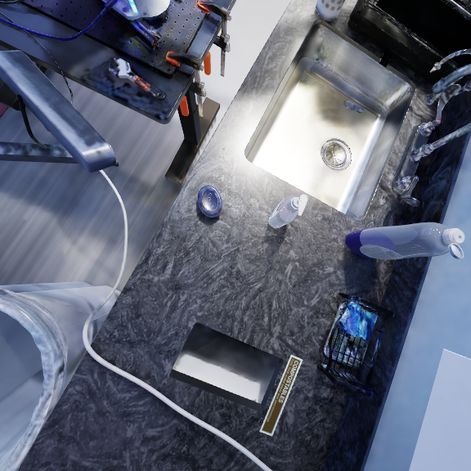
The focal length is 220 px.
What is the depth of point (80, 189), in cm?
126.0
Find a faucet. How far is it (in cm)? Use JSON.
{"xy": [412, 155], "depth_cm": 66.5}
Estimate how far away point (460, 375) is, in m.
0.112
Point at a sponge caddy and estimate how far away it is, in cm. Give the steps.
Pixel: (363, 302)
Edges: (342, 387), (368, 301)
Apparent size = √((368 - 342)² + (387 - 301)²) = 90 px
Actual size ≈ 19.4 cm
Distance = focal length · actual size / apparent size = 220 · 19.4 / 90 = 47.4 cm
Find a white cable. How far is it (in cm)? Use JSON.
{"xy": [109, 295], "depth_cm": 58.7}
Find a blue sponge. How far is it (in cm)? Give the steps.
Pixel: (362, 319)
Edges: (351, 335), (364, 310)
Apparent size = √((364 - 351)² + (335 - 310)²) = 28 px
Actual size ≈ 6.6 cm
Distance = focal length · actual size / apparent size = 220 · 6.6 / 28 = 51.9 cm
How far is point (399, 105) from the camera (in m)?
0.798
